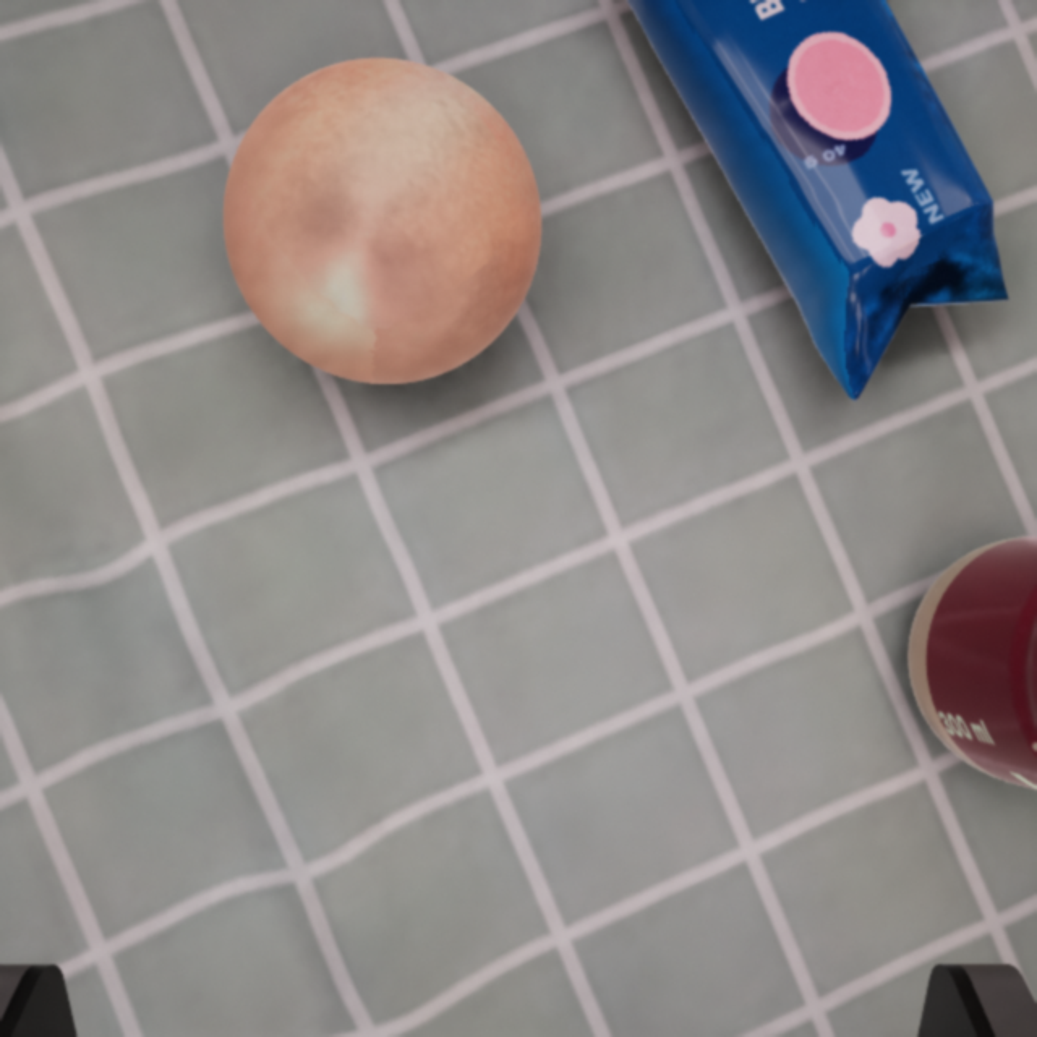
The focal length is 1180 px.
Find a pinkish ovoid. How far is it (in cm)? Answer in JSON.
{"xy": [443, 230], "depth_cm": 20.7}
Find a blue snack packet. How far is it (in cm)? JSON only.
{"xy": [791, 110], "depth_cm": 24.3}
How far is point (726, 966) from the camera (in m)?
0.27
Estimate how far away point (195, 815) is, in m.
0.25
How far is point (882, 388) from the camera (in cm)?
27.8
